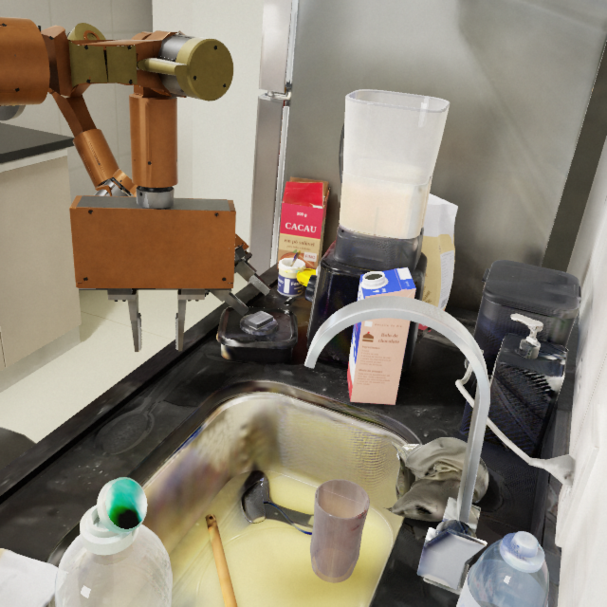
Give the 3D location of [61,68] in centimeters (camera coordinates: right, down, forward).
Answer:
(-17.8, -17.3, 46.0)

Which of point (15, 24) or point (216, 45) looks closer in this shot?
point (15, 24)

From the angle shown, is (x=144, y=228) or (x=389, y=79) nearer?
(x=144, y=228)

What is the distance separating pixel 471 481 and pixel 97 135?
1.096 metres

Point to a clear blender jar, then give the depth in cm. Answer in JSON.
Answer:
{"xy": [408, 124], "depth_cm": 84.5}

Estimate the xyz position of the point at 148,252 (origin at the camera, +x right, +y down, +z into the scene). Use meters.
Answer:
(-0.152, -0.050, 0.614)

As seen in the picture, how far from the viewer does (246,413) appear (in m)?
0.965

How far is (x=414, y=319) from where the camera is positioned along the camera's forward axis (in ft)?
1.753

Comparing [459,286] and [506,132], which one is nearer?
[506,132]

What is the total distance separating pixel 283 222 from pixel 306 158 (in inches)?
5.43

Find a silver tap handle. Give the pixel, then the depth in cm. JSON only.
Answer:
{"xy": [441, 563], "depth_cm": 57.9}

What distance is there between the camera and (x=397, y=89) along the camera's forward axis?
3.768 ft

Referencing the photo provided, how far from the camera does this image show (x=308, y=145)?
49.58 inches

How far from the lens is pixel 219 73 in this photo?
515 mm

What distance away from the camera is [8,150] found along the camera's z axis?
2.039 meters

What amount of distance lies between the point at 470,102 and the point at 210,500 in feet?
2.631

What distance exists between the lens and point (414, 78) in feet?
3.705

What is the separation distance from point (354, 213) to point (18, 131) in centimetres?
183.0

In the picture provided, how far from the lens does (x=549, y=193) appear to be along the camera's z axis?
1.111 meters
